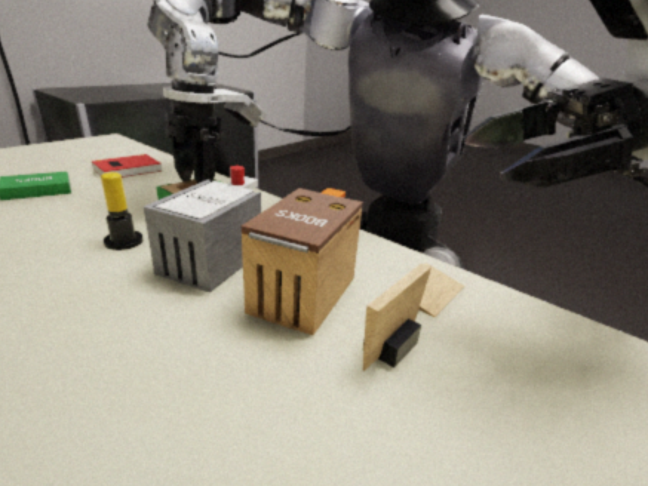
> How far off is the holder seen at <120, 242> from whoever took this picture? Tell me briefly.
Looks like 50.5 centimetres.
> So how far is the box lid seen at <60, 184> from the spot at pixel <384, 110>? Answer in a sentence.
It comes to 50.4 centimetres.
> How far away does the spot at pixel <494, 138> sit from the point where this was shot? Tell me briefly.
Close to 35.3 centimetres.
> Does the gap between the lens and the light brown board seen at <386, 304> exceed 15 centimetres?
Yes.
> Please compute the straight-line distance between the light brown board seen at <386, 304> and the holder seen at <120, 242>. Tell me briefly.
Looks like 35.4 centimetres.
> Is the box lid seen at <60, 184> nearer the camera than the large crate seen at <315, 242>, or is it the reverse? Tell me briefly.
Going with the large crate.
